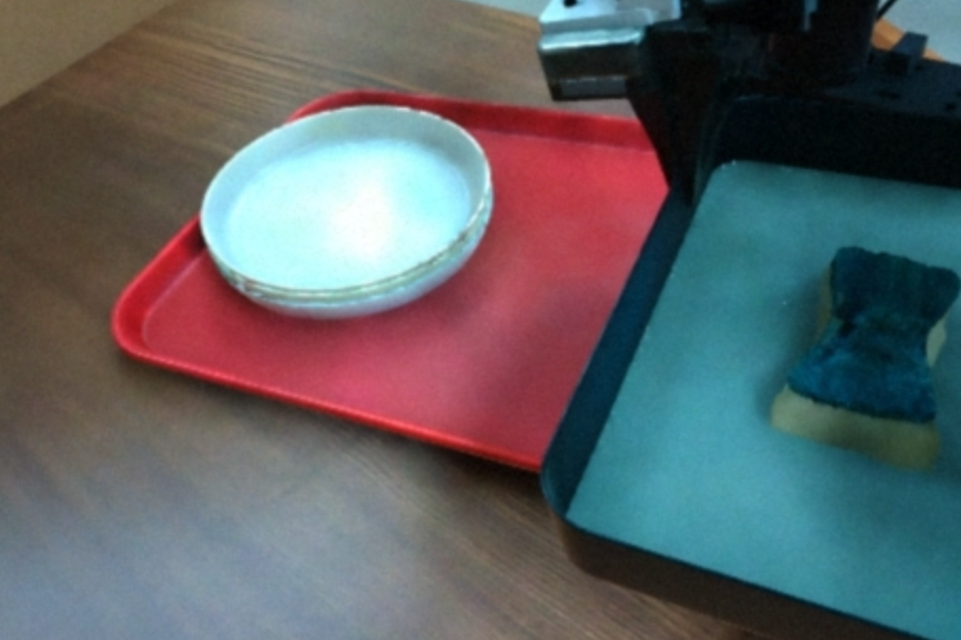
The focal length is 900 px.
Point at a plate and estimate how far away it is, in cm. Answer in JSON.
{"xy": [353, 305], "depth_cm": 51.5}
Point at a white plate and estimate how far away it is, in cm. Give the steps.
Pixel: (421, 193)
Opposite edges: (205, 235), (487, 164)
Size in pixels = √((487 − 205)² + (235 − 164)²) = 291 px
True size ≈ 18.5 cm
Distance from the camera = focal length × true size ÷ size in pixels = 900 × 18.5 ÷ 291 = 57.2 cm
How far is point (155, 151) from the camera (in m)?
0.718
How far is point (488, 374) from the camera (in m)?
0.490
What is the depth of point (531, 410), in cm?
46.7
